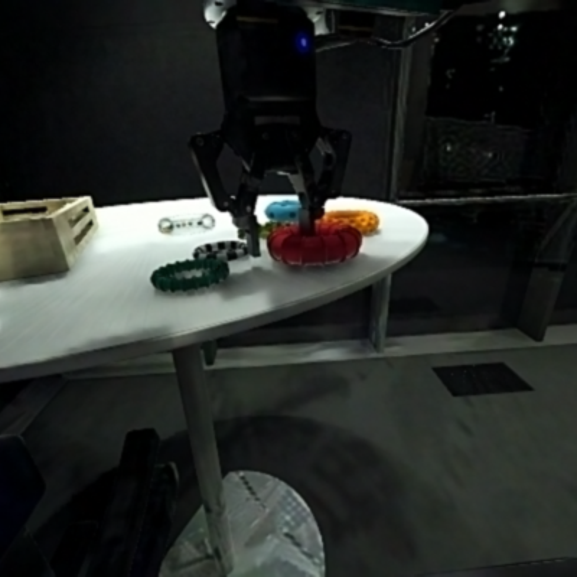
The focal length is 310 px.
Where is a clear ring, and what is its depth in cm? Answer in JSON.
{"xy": [186, 224], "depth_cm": 43.6}
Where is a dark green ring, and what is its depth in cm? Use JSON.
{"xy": [195, 283], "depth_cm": 23.7}
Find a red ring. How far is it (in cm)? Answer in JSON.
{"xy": [328, 251], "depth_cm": 27.4}
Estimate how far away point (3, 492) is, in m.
0.081
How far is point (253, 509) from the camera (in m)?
1.104
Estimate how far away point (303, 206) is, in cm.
29.8
